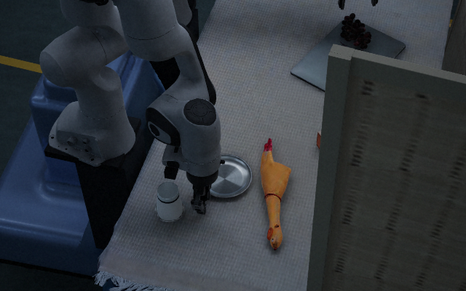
The white cup at pixel (170, 206) — how long is it, in feet?
Answer: 0.3
More than 0.08 feet wide: is that true of the white cup at pixel (170, 206)? Yes or no?
Answer: Yes
Depth reading at the white cup at pixel (170, 206), in feet?
Answer: 6.3
Which is nearer to us in this shot, the dark red grapes at pixel (348, 27) or the orange rubber chicken at pixel (269, 171)?
Answer: orange rubber chicken
